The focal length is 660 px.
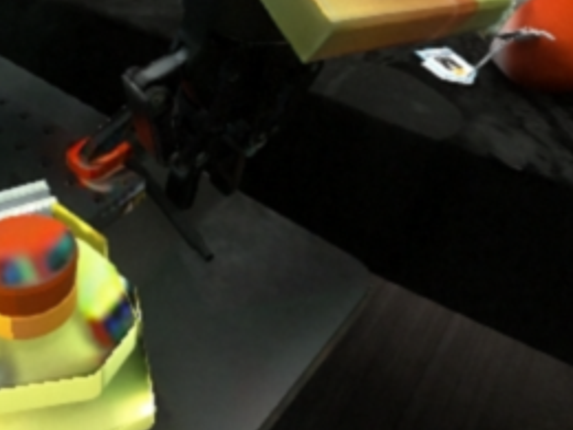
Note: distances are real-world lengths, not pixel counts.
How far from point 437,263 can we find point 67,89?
362 mm

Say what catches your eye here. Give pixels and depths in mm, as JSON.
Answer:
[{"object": "emergency stop button", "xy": [62, 360], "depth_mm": 242}, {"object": "pen", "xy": [190, 230], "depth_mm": 403}, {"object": "red plush toy", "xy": [549, 54], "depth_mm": 503}]

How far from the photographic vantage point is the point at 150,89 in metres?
0.330

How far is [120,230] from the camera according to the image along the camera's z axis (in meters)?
0.408

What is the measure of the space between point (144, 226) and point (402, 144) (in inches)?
7.62

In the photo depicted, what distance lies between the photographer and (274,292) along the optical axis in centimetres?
39.5

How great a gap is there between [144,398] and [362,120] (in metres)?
0.290

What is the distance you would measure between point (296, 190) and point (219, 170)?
128 mm

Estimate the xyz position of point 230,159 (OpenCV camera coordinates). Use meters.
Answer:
(-0.037, -0.036, 0.423)

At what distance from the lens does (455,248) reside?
517 mm

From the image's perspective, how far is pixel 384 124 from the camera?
18.94 inches

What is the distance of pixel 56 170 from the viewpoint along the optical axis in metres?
0.416

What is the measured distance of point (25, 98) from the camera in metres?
0.492

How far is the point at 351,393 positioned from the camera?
4.504 feet

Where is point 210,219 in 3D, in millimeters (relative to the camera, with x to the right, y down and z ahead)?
(-51, 2, 430)
